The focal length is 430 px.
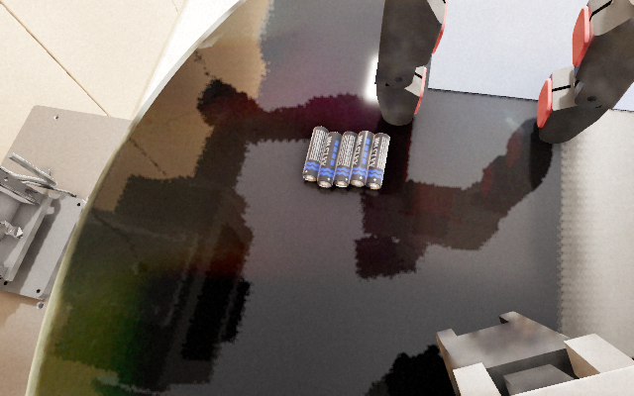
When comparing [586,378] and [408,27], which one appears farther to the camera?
[408,27]

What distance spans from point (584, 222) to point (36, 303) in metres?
0.75

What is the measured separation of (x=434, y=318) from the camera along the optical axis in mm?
321

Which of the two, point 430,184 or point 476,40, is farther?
point 476,40

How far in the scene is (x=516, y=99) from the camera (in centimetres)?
38.8

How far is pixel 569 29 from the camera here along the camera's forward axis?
411mm

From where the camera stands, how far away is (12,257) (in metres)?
0.65

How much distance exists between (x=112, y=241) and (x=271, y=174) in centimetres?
14.9

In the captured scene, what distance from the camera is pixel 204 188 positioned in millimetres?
380

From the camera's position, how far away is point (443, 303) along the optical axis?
324 millimetres

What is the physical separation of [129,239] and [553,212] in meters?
0.35

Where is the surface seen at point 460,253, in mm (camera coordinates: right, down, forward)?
(114, 44, 338)

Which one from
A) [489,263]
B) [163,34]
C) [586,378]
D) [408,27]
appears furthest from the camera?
[163,34]

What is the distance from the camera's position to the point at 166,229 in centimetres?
36.8

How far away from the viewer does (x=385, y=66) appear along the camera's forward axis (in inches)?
12.25

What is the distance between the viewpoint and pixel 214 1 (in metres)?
1.46

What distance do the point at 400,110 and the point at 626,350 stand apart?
0.793 feet

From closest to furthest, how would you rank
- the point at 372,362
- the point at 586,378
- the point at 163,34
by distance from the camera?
the point at 586,378 → the point at 372,362 → the point at 163,34

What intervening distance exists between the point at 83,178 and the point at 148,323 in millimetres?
518

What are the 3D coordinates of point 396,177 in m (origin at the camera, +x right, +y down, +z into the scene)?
(0.069, -0.018, 0.368)

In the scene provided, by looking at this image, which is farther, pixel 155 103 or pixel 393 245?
pixel 155 103

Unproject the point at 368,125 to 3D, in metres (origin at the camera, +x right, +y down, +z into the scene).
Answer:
(0.047, -0.067, 0.391)

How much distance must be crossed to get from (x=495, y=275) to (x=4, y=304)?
0.73 m
